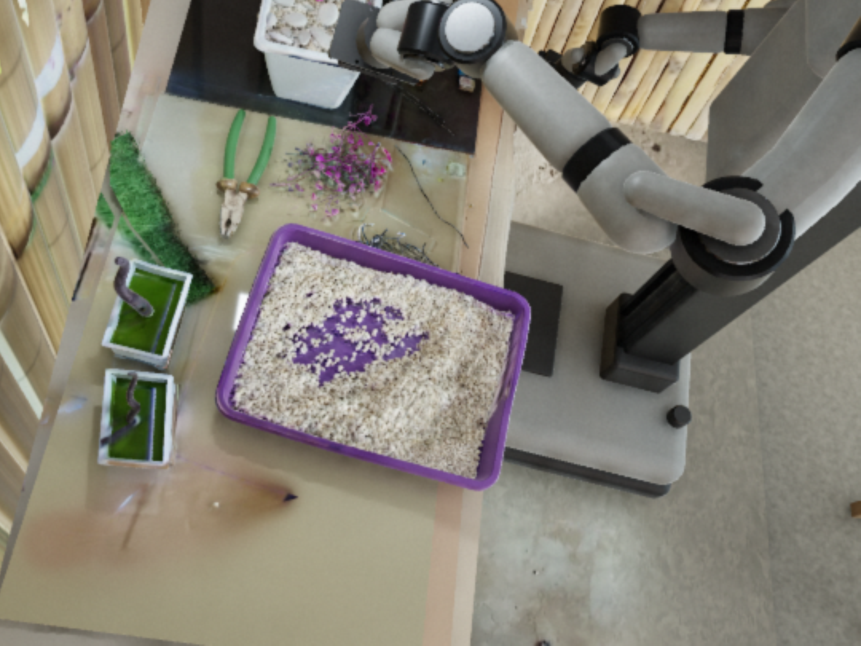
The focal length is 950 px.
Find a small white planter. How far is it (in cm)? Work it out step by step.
Position in the image: (160, 299)
Edge pixels: (130, 358), (156, 265)
Size in pixels = √((156 - 130)² + (358 - 265)²) = 97 px
Physical size ≈ 10.8 cm
Distance from the camera = focal length · physical size / size in pixels = 950 · 10.8 / 97 = 105.8 cm
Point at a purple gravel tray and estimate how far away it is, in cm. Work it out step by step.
Position in the image: (372, 329)
Edge pixels: (240, 314), (513, 399)
Size in pixels = √((513 - 240)² + (399 - 314)²) = 286 px
Physical size ≈ 32.1 cm
Distance from the camera = focal length · physical size / size in pixels = 950 · 32.1 / 286 = 106.6 cm
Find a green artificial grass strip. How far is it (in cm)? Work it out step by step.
Position in the image: (137, 195)
Edge pixels: (134, 228), (168, 209)
Size in pixels = √((168 - 134)² + (228 - 209)²) = 39 px
Physical size ≈ 4.8 cm
Distance from the camera = focal length · physical size / size in pixels = 950 · 4.8 / 39 = 116.9 cm
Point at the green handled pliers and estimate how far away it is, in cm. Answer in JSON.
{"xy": [225, 185], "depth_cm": 115.9}
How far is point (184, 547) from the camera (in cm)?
99.4
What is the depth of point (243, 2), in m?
1.30
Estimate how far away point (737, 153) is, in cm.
116.2
